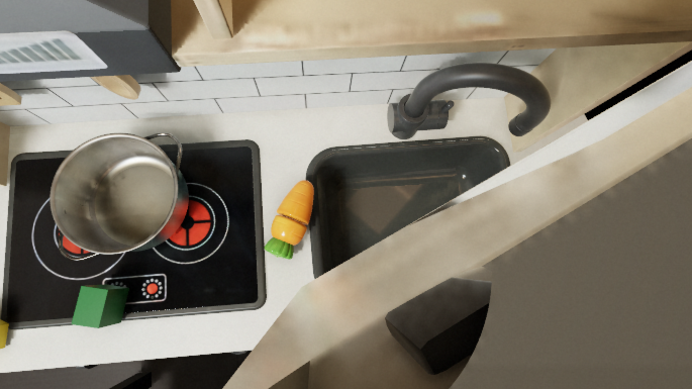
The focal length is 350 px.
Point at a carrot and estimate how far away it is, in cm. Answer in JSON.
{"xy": [291, 207], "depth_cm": 36.9}
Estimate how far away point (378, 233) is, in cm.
46.8
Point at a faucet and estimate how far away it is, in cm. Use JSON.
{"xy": [513, 82], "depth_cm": 28.9}
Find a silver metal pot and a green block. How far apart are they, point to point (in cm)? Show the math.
Silver metal pot: pixel (92, 205), depth ≈ 38.9 cm
Green block: pixel (93, 298), depth ≈ 34.1 cm
Gap in the image plane ≈ 9.7 cm
Depth gap = 38.9 − 34.1 = 4.8 cm
Distance = √(gap in the image plane² + depth gap²) = √(9.7² + 4.8²) = 10.8 cm
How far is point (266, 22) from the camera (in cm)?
15.1
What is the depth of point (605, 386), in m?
0.016
